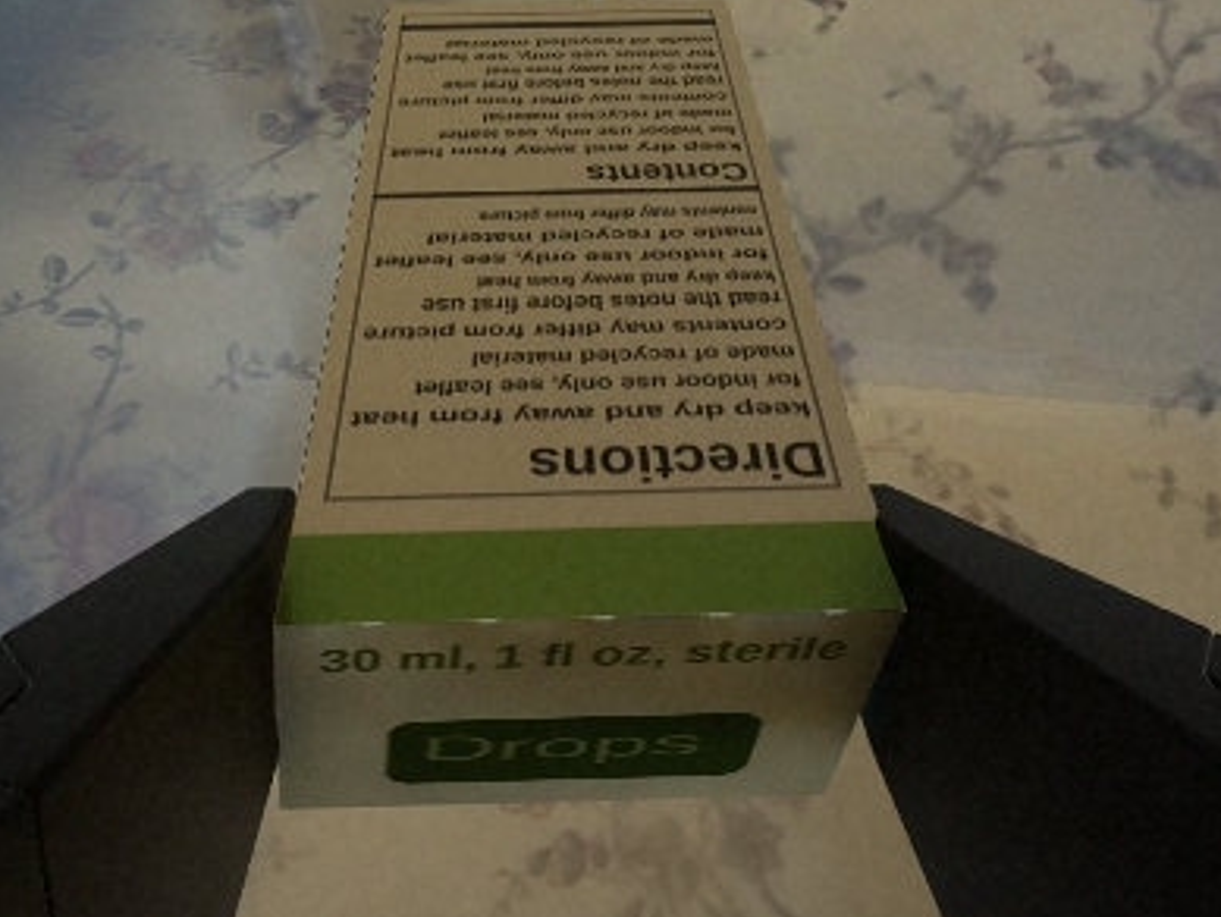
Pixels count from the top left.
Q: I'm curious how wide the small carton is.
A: 45 millimeters
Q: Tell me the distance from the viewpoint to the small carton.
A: 98 millimeters
